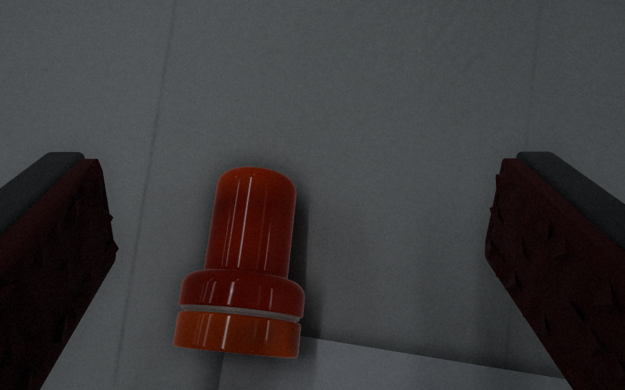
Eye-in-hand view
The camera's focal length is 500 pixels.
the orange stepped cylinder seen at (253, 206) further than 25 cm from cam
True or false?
false
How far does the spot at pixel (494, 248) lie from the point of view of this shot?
approximately 3 in
